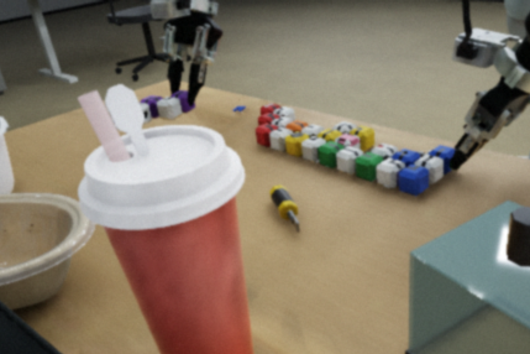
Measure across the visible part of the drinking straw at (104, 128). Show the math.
Physical size ≈ 4.0 cm
Endpoints: (86, 93), (122, 161)
Apparent size = sqrt((122 - 86)^2 + (161 - 93)^2) = 77 px
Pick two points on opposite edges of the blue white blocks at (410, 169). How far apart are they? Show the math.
Physical size ≈ 9.2 cm
Endpoints: (376, 169), (449, 171)
Apparent size = sqrt((449 - 376)^2 + (171 - 169)^2) = 73 px
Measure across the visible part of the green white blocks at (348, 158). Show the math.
Physical size ≈ 3.5 cm
Endpoints: (344, 173), (353, 147)
Apparent size = sqrt((353 - 344)^2 + (173 - 147)^2) = 28 px
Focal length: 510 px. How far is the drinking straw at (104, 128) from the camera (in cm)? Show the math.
Depth = focal length * physical size / apparent size = 510 * 4.0 / 77 = 26.5 cm
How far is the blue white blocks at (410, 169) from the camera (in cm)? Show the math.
Depth = focal length * physical size / apparent size = 510 * 9.2 / 73 = 64.3 cm
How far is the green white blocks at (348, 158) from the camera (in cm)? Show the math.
Depth = focal length * physical size / apparent size = 510 * 3.5 / 28 = 63.8 cm
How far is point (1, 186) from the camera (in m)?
0.67
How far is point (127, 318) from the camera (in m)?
0.45
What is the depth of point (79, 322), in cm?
45.5
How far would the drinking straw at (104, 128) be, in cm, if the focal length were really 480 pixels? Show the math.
Depth = focal length * physical size / apparent size = 480 * 4.0 / 77 = 24.9 cm
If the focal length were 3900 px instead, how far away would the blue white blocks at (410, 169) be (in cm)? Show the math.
Depth = focal length * physical size / apparent size = 3900 * 9.2 / 73 = 491.5 cm
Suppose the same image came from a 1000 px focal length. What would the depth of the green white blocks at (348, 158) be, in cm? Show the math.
Depth = focal length * physical size / apparent size = 1000 * 3.5 / 28 = 125.0 cm
